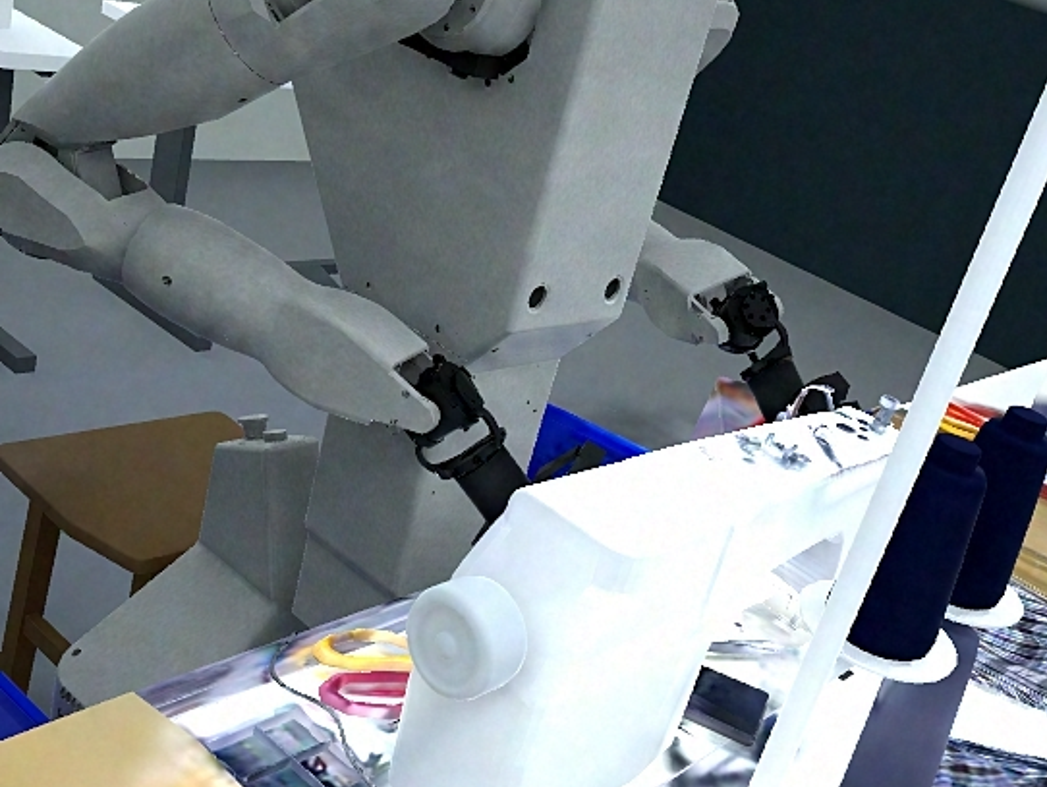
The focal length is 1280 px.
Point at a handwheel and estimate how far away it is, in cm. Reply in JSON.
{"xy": [462, 644], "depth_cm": 84.8}
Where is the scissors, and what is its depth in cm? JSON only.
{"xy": [371, 673], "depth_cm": 108.1}
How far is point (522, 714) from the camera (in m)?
0.895
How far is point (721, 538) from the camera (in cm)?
98.9
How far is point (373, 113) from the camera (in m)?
1.270
